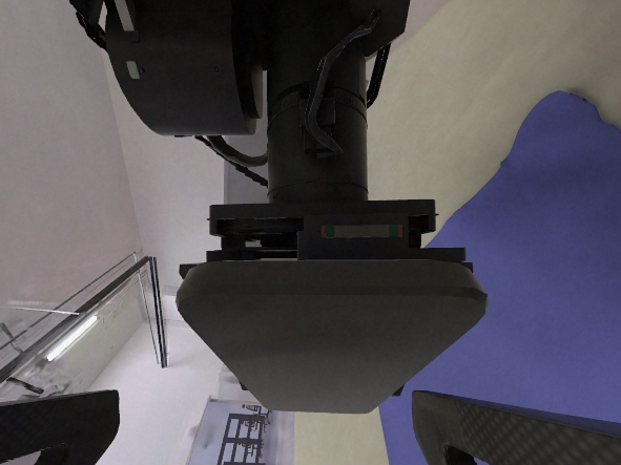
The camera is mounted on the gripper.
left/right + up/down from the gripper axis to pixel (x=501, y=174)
The gripper should go 21.1 cm right and 14.3 cm up.
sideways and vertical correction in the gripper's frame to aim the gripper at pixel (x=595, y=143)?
To center pixel (x=595, y=143) on the tool axis, the gripper moves 21.7 cm right and 13.5 cm up.
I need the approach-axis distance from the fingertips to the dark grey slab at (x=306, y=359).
About 0.8 cm along the axis.
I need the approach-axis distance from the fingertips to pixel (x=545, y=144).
About 8.6 cm along the axis.
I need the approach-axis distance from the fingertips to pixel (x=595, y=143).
About 6.4 cm along the axis.
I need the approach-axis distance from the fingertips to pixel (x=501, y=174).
About 12.4 cm along the axis.
